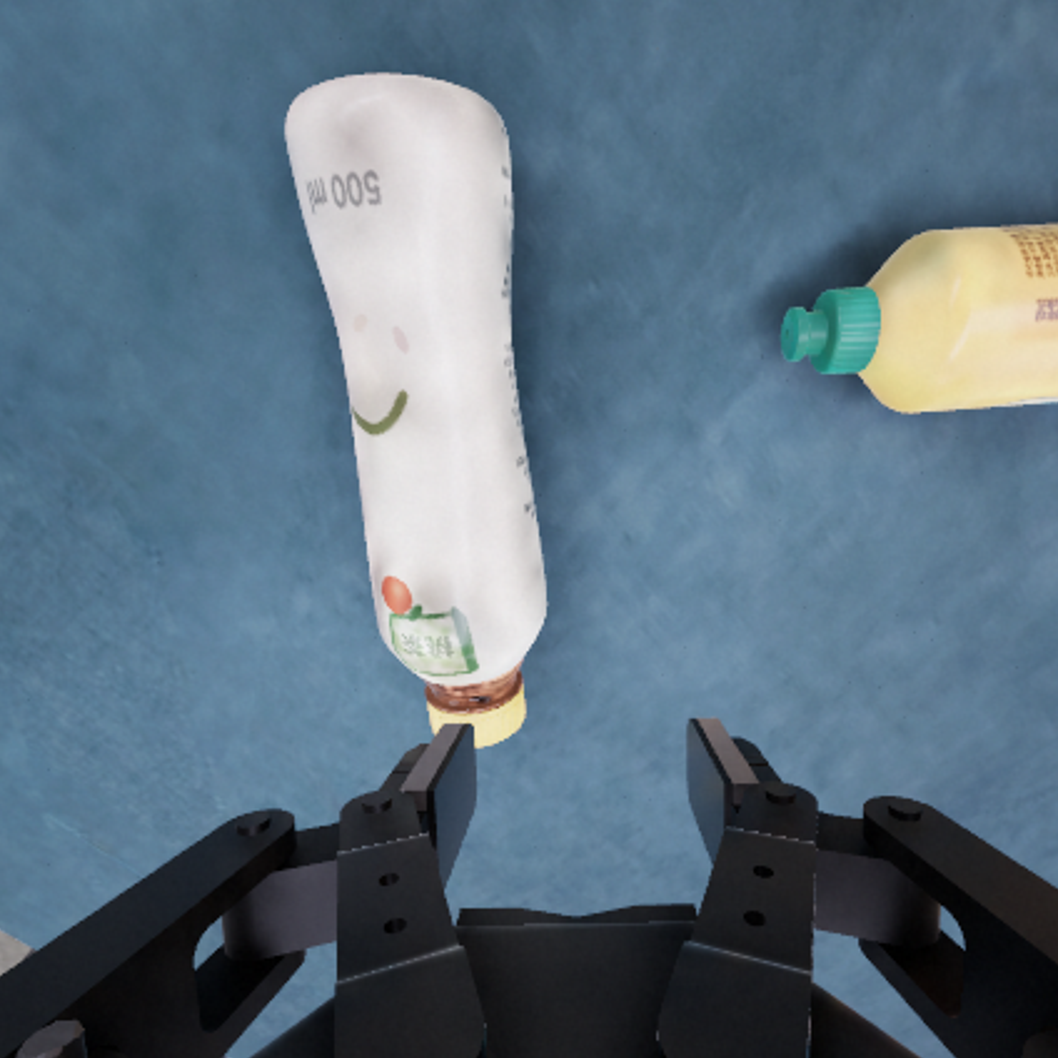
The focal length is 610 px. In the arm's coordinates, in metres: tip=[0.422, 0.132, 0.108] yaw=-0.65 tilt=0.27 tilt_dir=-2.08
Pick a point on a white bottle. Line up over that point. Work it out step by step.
White bottle: pixel (442, 515)
Spot straight below the gripper: (569, 557)
Gap right in the picture ~ -0.041 m
Gap up in the picture ~ 0.041 m
Picture right, in the arm's axes = (cos(yaw), sin(yaw)) = (cos(-0.65), sin(-0.65)) = (0.796, -0.605)
Picture up, in the arm's axes = (-sin(yaw), cos(yaw)) = (0.605, 0.796)
Move = gap right * picture right + gap up * picture up = -0.041 * (0.796, -0.605) + 0.041 * (0.605, 0.796) = (-0.008, 0.057) m
Goal = tip + move = (0.422, 0.132) + (-0.008, 0.057) = (0.414, 0.189) m
Distance to move = sqrt((-0.008)**2 + 0.057**2) = 0.058 m
Lined up to begin with (within 0.02 m)? 0.058 >= 0.02, so no
